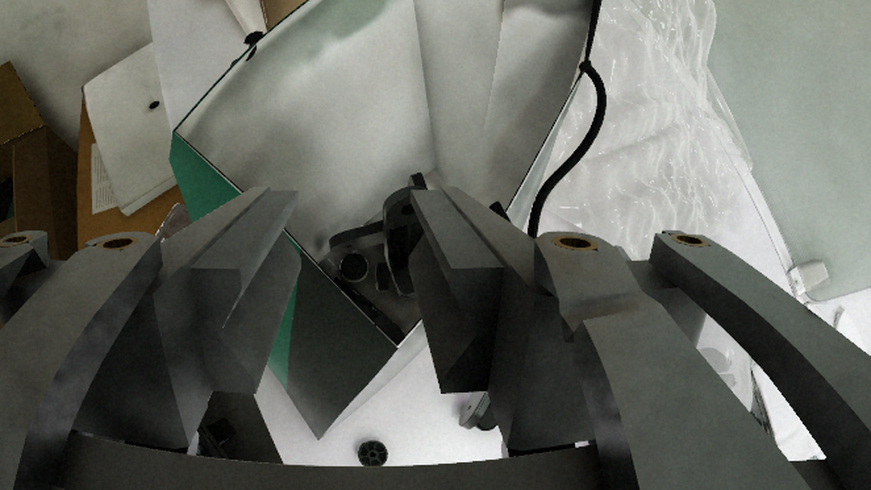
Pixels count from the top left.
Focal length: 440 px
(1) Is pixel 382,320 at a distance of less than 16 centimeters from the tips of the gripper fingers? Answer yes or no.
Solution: no
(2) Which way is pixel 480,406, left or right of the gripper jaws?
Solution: Pretty sure it's right.
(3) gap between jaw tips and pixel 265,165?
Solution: About 6.5 inches from pixel 265,165.
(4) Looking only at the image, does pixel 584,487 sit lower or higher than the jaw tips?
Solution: In the image, pixel 584,487 appears lower than the jaw tips.
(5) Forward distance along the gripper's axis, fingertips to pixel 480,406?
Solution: Close to 5.4 inches.
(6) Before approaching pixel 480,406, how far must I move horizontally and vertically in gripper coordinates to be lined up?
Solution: Shift 3.3 inches right and 6.9 inches down.
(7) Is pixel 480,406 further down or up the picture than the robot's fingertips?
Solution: Pixel 480,406 is further down in the picture.
